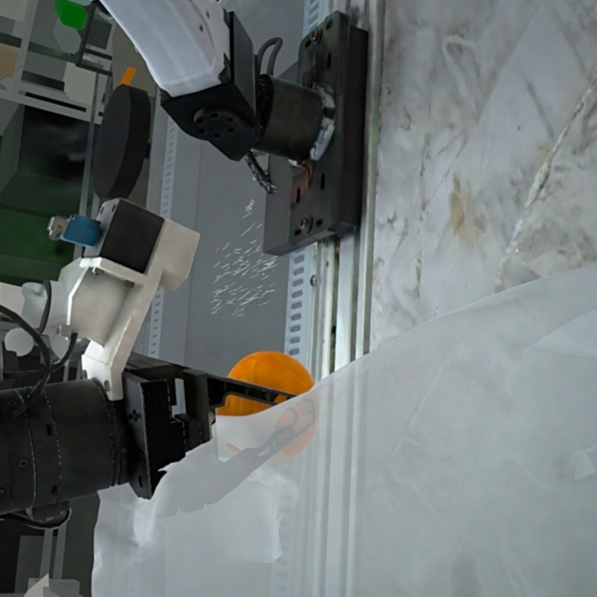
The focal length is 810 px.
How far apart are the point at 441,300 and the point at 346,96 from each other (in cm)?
22.7

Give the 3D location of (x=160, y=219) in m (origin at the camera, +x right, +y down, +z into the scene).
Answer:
(-0.067, -0.038, 0.393)

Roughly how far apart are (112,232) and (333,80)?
14.75 inches

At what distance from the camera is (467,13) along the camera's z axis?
604mm

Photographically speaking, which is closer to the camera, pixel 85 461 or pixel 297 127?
pixel 85 461

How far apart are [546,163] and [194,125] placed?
270 millimetres

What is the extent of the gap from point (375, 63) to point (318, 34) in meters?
0.06

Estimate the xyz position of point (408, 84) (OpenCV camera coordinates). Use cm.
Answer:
(8.7, -16.9, 65.4)

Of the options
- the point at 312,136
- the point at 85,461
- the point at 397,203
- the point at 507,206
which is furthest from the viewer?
the point at 312,136

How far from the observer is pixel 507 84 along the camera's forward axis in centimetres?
55.4

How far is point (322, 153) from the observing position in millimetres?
691

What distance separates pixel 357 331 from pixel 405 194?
116 millimetres

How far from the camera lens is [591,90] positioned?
49.0 cm

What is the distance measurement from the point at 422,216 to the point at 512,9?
0.15 meters

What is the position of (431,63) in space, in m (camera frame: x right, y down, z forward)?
(0.102, -0.180, 0.632)

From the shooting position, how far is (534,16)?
1.780 feet

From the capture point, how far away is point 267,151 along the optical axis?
0.69 m

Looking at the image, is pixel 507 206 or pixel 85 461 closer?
pixel 85 461

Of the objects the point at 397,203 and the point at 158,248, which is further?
the point at 397,203

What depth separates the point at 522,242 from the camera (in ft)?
1.70

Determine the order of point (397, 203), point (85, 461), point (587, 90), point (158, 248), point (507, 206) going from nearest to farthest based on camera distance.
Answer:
point (85, 461)
point (158, 248)
point (587, 90)
point (507, 206)
point (397, 203)

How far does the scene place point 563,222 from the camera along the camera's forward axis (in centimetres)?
49.1

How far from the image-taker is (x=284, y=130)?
26.54 inches
